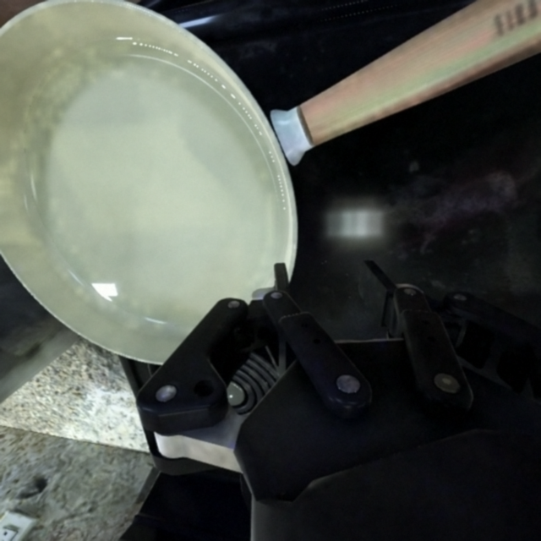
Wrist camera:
Is the surface at [489, 186] sitting left or right of the fingertips? Tell me briefly.
Answer:
Right!
Which way and how far, horizontally and vertically, to line the fingers up with the surface at [521, 43] in m? Answer in a sentence.
Answer:
Jog 0.091m right and 0.117m up.
in my own camera frame should I move up or down so I'm pointing straight at the surface at [504, 121]
Tell me briefly.
Answer:
Up in the wrist-cam view.
